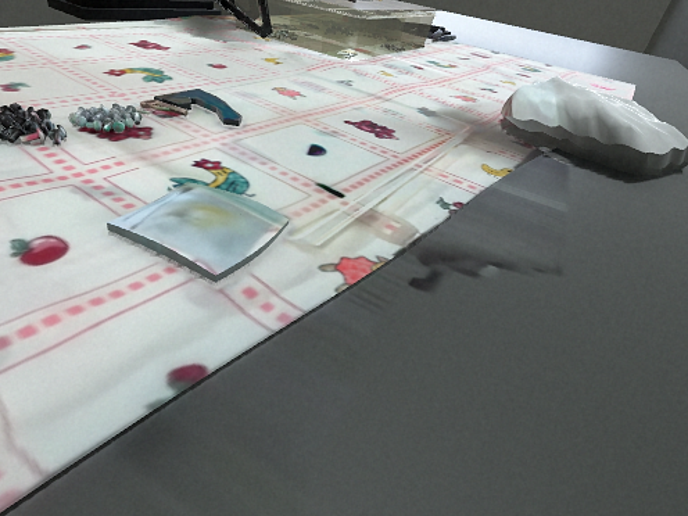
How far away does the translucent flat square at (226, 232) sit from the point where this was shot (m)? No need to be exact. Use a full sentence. Measured from the camera, the translucent flat square at (226, 232) is 0.15 m away.
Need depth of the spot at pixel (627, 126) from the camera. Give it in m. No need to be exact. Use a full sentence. The depth at the spot at pixel (627, 126) is 0.28 m.
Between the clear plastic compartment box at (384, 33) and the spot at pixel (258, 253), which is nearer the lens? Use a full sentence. In the depth comparison of the spot at pixel (258, 253) and the clear plastic compartment box at (384, 33), the closer one is the spot at pixel (258, 253).
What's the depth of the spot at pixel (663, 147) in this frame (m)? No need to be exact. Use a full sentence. From the viewpoint of this photo, the spot at pixel (663, 147) is 0.30 m away.
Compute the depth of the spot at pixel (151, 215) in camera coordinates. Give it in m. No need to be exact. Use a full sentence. The photo places the spot at pixel (151, 215) at a depth of 0.16 m.
